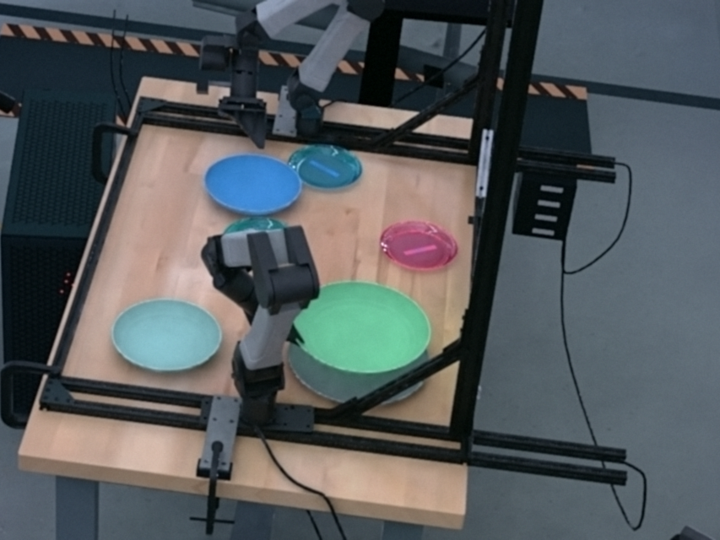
distance the teal clear plate at (326,175) to the surface at (505,419) (feet): 3
the teal clear plate at (326,175) z-depth (feet): 13
foreground pick, the large green plate at (375,322) vs the surface at (572,199): large green plate at (375,322)
the pink clear plate at (421,237) range from camera (feet): 12
far object the light green plate at (154,326) vs the surface at (553,300): surface at (553,300)
front-most of the blue plate at (269,188), the surface at (584,220): blue plate at (269,188)
the surface at (300,256) depth value (feet): 10
direct distance the light green plate at (154,326)–the pink clear plate at (421,237) (feet): 2
